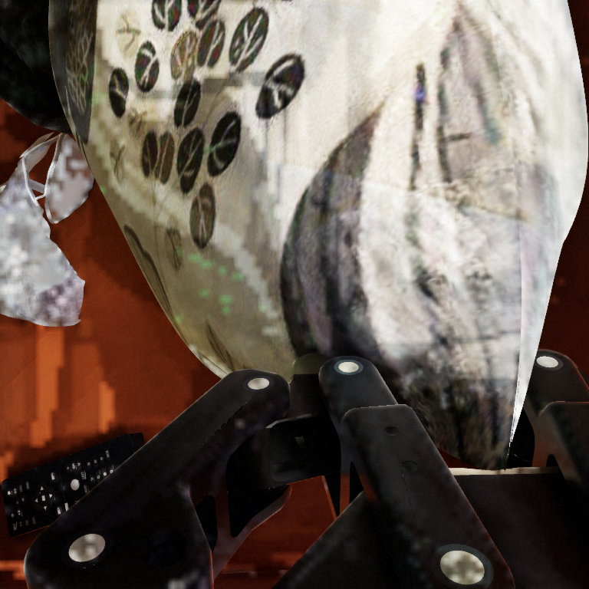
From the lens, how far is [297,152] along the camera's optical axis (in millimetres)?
154

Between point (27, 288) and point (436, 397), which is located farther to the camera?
point (27, 288)

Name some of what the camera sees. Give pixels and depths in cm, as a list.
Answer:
- crumpled cloth (26, 274): 54.1 cm

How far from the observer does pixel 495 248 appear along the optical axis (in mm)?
122

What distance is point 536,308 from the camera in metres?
0.116

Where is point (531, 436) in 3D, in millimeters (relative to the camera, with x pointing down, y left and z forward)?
(29, -49, 127)

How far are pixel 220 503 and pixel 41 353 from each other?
0.568m

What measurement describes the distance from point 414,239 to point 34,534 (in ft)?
1.896

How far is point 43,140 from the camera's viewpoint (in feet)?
2.049

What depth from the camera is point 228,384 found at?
119mm

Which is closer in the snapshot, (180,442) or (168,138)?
(180,442)

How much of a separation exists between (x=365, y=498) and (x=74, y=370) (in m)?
0.554

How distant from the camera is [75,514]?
8.6cm

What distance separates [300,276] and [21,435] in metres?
0.556

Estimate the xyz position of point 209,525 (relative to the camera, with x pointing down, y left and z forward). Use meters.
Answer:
(0.039, 0.014, 0.105)

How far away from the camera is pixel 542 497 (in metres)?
0.091

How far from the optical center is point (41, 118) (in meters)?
0.450

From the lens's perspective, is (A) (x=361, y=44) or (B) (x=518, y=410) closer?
(B) (x=518, y=410)
